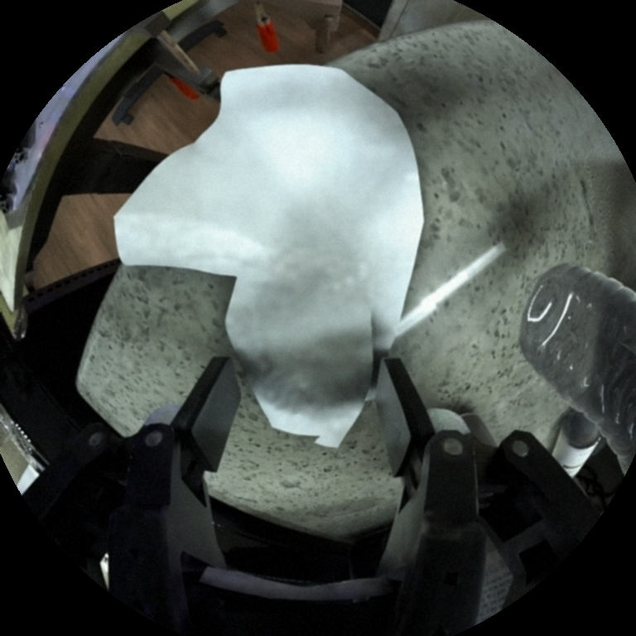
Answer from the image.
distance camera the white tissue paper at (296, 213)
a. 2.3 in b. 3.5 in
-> a.
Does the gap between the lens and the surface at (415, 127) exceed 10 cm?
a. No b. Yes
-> a.
